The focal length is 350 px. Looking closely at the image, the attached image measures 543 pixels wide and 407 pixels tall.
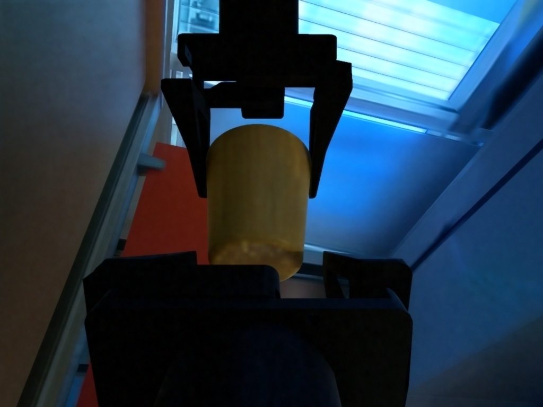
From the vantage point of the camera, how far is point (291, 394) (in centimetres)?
8.5

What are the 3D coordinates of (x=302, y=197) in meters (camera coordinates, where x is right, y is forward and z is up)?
(0.019, 0.215, 0.003)

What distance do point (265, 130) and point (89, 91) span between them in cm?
55.2

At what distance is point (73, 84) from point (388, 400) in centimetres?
62.5

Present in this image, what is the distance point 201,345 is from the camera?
0.10m

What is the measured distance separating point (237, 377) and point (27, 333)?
612 millimetres

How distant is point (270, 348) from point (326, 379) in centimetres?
1.9

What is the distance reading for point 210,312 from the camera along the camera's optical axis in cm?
10.8

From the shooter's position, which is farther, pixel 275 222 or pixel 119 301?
pixel 275 222

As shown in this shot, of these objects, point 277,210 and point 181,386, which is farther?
point 277,210

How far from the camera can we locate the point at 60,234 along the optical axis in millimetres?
614

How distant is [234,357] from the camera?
0.09 metres

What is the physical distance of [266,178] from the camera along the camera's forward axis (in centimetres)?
20.3

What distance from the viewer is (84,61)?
0.59 metres

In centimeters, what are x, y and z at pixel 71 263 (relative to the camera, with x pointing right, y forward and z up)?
(-39.8, 70.2, -11.9)

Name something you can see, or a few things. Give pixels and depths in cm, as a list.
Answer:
- yellow plastic cup [259,230]: 18.4 cm

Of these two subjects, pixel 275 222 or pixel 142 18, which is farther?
pixel 142 18

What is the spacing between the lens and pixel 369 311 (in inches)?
4.26
